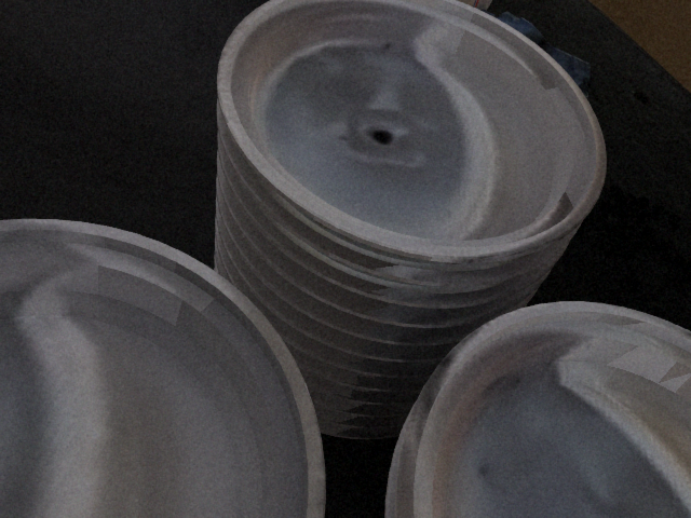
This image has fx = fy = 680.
nearer of the spot at (312, 516) and the spot at (375, 124) = the spot at (312, 516)
the spot at (505, 171) z distance from camera = 12.2 inches
the spot at (546, 241) camera range = 10.0 inches
